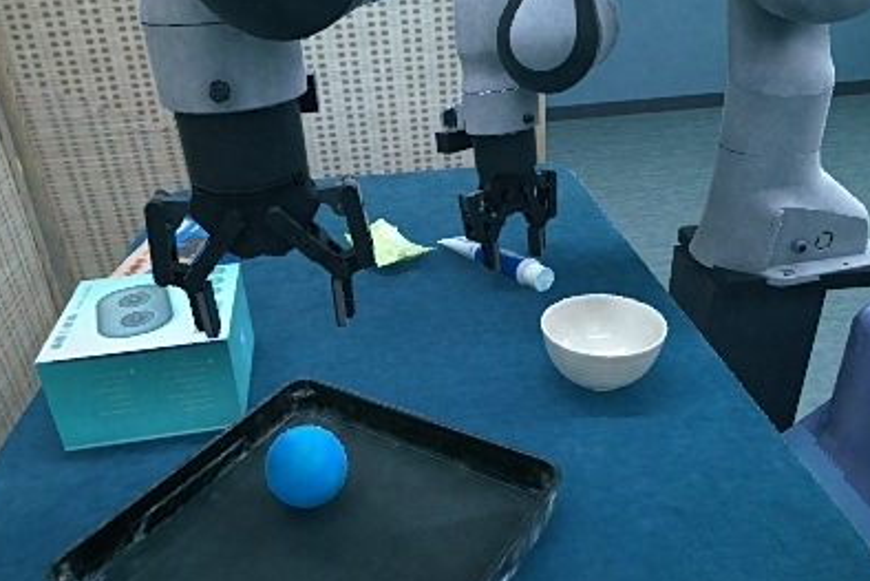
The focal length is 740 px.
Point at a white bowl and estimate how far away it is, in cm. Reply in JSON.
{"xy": [619, 330], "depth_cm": 76.1}
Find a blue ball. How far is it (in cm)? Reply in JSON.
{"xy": [294, 480], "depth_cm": 56.2}
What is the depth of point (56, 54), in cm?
127.8
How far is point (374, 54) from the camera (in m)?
1.337
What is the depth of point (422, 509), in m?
0.589
